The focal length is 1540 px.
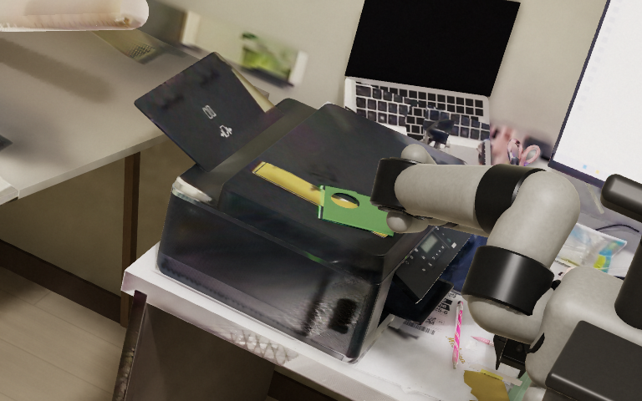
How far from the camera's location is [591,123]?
2.731m

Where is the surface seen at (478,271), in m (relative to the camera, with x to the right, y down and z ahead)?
(0.181, 0.082, 1.772)

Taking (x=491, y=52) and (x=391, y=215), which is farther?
(x=491, y=52)

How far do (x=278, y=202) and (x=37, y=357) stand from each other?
123.2 cm

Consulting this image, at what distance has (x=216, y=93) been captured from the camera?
2.563 metres

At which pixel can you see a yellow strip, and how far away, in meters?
(292, 184), 2.385 meters

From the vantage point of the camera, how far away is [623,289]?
1.717 m

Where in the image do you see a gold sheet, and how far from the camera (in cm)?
(478, 382), 239.8 cm

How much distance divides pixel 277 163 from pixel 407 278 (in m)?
0.281

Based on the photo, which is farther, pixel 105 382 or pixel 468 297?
pixel 105 382

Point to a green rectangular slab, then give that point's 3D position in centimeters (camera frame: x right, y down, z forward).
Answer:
(371, 221), at (7.7, 3.2, 234.1)

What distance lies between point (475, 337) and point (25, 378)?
1.212 metres

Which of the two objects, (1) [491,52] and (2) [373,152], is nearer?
(2) [373,152]

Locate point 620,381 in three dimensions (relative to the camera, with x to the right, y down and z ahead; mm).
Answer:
(313, 189, 1612)

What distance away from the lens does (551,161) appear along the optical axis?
2791mm

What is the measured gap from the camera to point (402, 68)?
113.44 inches

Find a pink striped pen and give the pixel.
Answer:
(456, 348)

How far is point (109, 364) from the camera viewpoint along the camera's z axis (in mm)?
3416

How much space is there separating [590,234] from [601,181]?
0.401 ft

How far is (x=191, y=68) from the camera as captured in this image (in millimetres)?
2568

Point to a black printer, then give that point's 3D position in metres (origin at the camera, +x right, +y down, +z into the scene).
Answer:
[247, 224], at (-0.112, 0.036, 2.335)

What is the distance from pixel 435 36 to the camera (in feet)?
9.364
